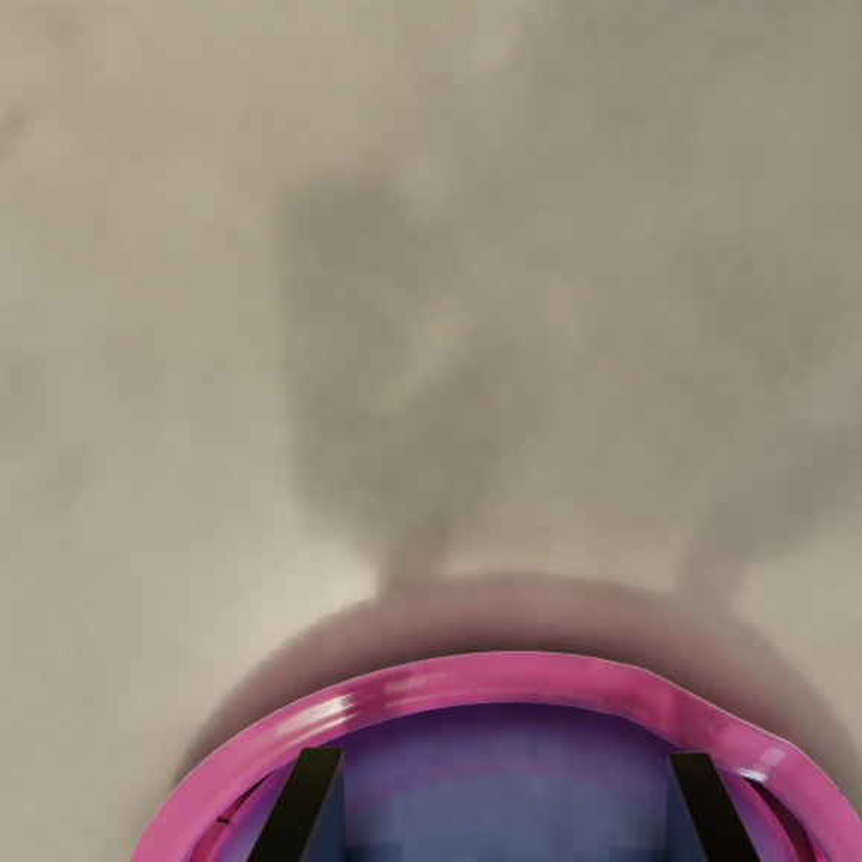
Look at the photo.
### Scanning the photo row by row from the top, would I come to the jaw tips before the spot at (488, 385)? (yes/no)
No.

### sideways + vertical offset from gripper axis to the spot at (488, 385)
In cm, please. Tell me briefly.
You'd move 0.3 centimeters left and 7.2 centimeters up.

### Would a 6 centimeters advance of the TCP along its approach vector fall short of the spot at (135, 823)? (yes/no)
No

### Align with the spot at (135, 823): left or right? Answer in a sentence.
To center on the spot at (135, 823), the arm must translate left.

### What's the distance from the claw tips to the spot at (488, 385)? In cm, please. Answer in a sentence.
The separation between the fingertips and the spot at (488, 385) measures 7.6 centimeters.

